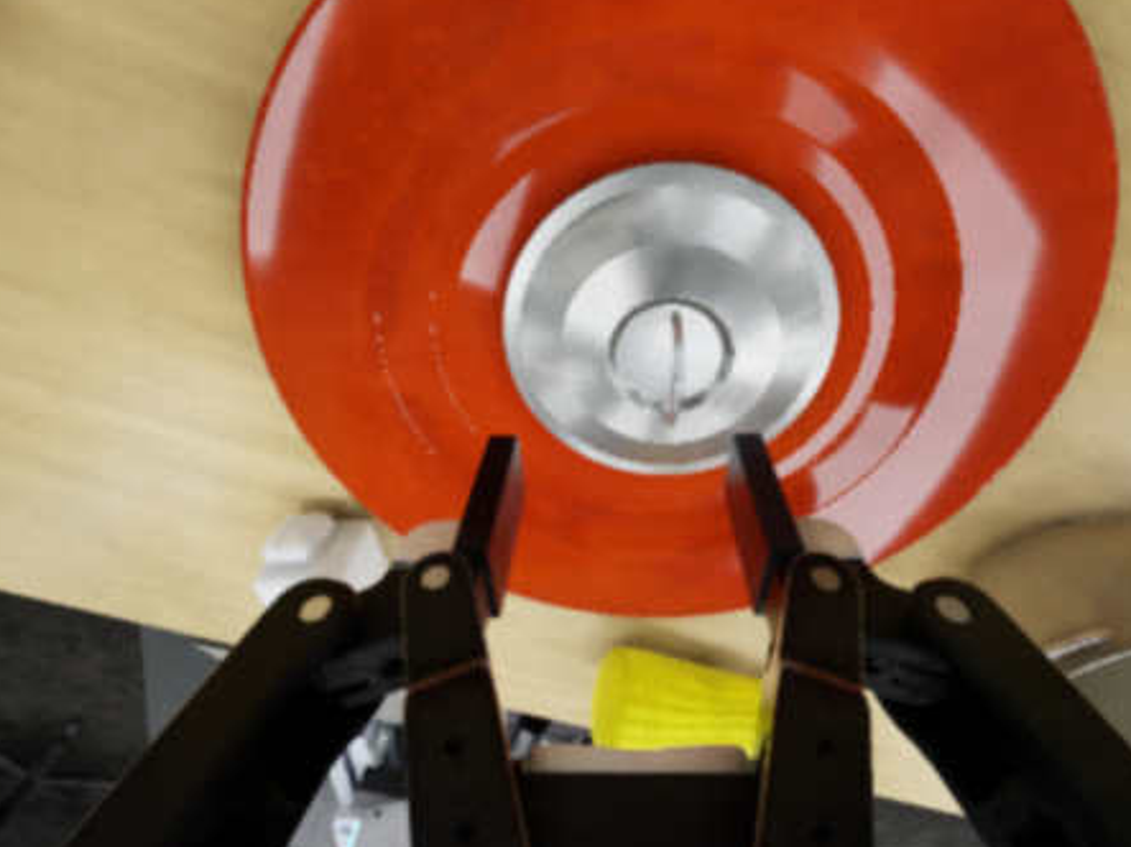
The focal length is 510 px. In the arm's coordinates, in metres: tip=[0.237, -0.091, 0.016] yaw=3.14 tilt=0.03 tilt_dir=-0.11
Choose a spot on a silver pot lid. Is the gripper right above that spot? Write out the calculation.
Silver pot lid: pixel (644, 358)
Where the gripper would land: (625, 375)
Gap right in the image: about 0.006 m
Gap up in the image: about 0.007 m
Image right, in the arm's axes = (cos(yaw), sin(yaw)) = (cos(3.14), sin(3.14)) = (-1.000, 0.002)
Image up, in the arm's axes = (-sin(yaw), cos(yaw)) = (-0.002, -1.000)
Move = gap right * image right + gap up * image up = 0.006 * (-1.000, 0.002) + 0.007 * (-0.002, -1.000) = (-0.006, -0.007) m
Target = tip + move = (0.237, -0.091) + (-0.006, -0.007) = (0.231, -0.098) m
Length of the move = sqrt((-0.006)^2 + (-0.007)^2) = 0.009 m
Lined up (within 0.02 m)? 0.009 < 0.02, so yes
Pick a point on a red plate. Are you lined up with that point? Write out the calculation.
Red plate: pixel (953, 121)
Where the gripper would land: (625, 375)
Gap right in the image: about 0.082 m
Gap up in the image: about 0.077 m
Image right, in the arm's axes = (cos(yaw), sin(yaw)) = (cos(3.14), sin(3.14)) = (-1.000, 0.002)
Image up, in the arm's axes = (-sin(yaw), cos(yaw)) = (-0.002, -1.000)
Move = gap right * image right + gap up * image up = 0.082 * (-1.000, 0.002) + 0.077 * (-0.002, -1.000) = (-0.082, -0.077) m
Target = tip + move = (0.237, -0.091) + (-0.082, -0.077) = (0.155, -0.168) m
Length of the move = sqrt((-0.082)^2 + (-0.077)^2) = 0.112 m
Lined up (within 0.02 m)? 0.112 >= 0.02, so no
